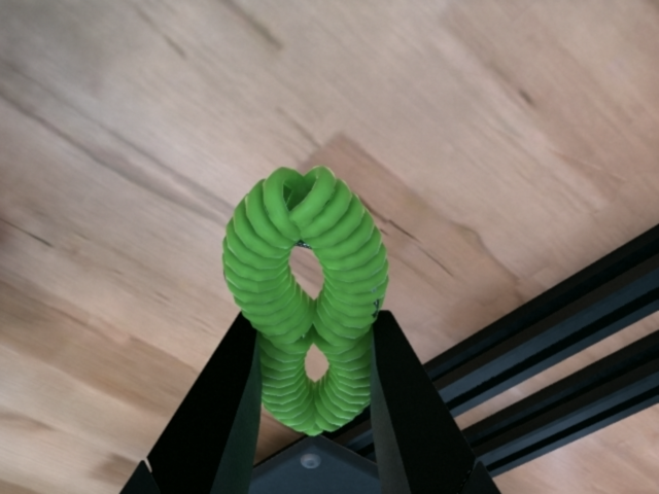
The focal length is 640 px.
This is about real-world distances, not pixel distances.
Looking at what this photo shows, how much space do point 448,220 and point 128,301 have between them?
5.19 inches

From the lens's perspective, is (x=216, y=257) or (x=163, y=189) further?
(x=216, y=257)

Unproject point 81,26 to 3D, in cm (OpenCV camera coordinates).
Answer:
(-7.1, -6.3, 18.2)

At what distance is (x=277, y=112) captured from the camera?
0.659ft

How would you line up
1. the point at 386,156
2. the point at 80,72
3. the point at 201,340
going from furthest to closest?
the point at 201,340, the point at 386,156, the point at 80,72

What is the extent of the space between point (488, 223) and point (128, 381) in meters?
0.178

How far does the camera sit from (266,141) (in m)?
0.208

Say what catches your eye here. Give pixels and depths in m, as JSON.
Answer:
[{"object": "green ring", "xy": [362, 265], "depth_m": 0.095}]

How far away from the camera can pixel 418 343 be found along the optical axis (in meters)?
0.276

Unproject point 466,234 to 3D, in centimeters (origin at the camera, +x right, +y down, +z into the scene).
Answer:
(5.1, -0.5, 23.4)

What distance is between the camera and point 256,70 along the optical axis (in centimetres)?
19.1

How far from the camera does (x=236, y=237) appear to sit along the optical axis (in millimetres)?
93

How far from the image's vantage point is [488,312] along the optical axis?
263 millimetres

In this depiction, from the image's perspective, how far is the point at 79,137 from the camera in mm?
207

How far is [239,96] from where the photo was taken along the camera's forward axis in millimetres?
197

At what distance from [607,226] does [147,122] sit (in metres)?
0.165

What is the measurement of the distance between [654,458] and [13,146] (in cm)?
33.9

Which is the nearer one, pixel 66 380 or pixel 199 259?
pixel 199 259
